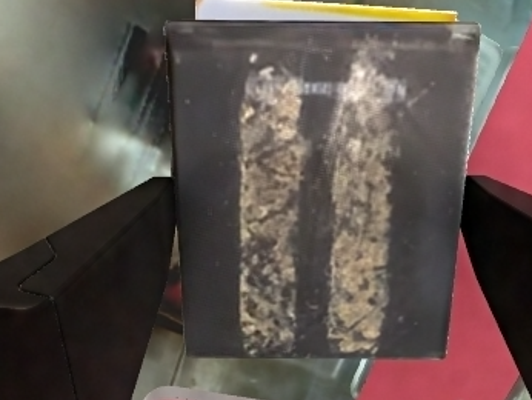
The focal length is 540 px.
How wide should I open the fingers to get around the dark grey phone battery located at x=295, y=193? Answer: 60 millimetres
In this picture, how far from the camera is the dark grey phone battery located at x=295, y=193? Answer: 111 millimetres
